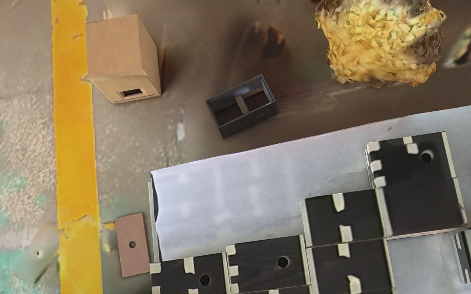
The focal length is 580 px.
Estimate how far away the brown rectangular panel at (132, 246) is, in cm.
198.2
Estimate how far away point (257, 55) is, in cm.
213.3
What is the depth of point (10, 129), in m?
2.173
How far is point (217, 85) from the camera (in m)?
2.121
